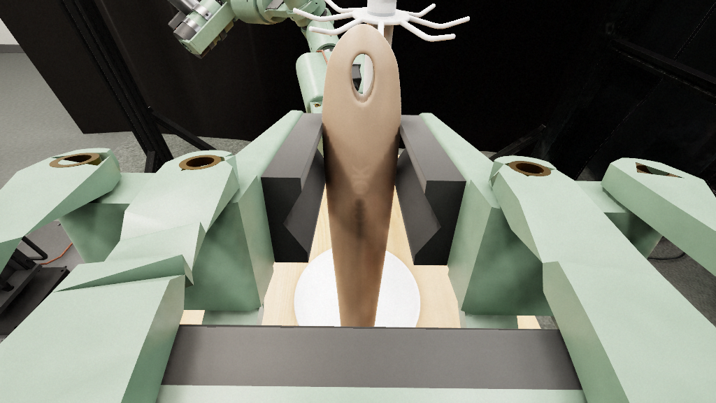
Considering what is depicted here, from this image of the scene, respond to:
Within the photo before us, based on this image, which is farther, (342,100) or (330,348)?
(342,100)

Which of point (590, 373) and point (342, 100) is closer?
point (590, 373)

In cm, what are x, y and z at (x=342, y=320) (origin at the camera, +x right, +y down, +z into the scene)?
(-0.7, 5.4, 13.2)

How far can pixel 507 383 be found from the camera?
0.072 feet

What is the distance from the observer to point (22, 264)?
2.289 feet

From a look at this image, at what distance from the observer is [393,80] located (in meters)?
0.080

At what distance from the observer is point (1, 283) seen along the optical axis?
25.80 inches

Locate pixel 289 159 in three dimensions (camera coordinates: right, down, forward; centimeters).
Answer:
(-1.5, -0.9, 6.2)

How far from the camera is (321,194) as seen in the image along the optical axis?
0.286 feet

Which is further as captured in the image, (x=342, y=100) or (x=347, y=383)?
(x=342, y=100)

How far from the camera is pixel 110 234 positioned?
0.151 ft

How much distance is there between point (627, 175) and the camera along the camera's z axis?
0.044 meters

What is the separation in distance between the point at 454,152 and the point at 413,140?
1.2 centimetres

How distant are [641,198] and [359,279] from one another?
3.43 inches

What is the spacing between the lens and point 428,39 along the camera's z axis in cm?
17.6

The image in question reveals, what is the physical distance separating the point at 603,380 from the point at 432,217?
0.046 metres
